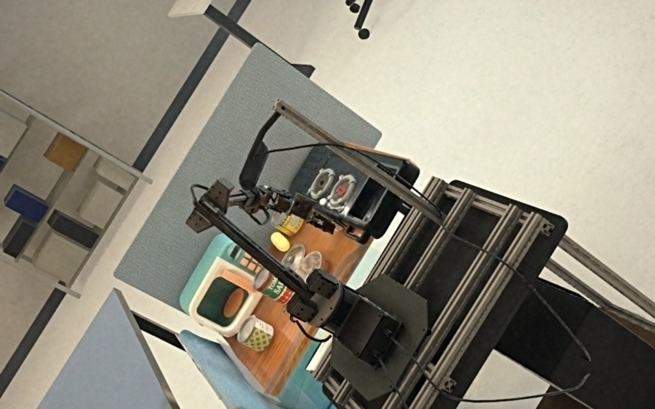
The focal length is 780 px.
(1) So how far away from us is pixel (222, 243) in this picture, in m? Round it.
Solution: 1.9 meters
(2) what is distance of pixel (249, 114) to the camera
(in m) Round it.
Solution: 2.0 meters
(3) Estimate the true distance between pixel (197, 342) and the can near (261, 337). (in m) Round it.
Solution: 0.2 meters
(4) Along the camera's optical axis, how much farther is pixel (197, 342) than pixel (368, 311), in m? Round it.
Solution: 0.5 meters
